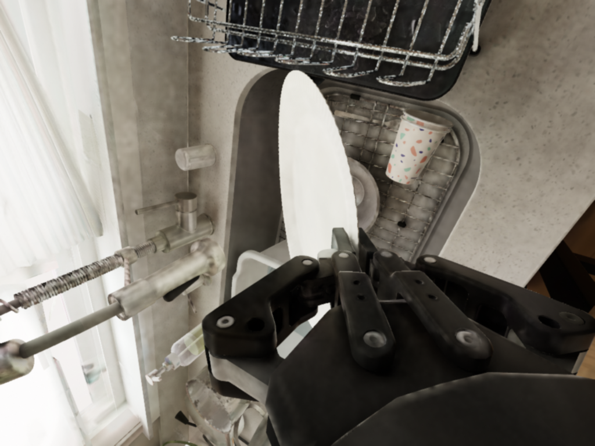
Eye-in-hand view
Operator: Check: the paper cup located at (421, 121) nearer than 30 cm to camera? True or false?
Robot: false
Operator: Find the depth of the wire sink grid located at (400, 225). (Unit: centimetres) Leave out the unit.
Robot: 60
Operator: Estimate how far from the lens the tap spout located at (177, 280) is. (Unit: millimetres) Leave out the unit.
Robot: 310
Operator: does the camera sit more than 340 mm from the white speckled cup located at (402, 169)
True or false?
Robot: true
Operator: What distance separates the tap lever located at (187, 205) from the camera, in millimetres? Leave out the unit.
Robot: 532
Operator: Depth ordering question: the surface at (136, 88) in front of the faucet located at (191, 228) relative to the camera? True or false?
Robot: true
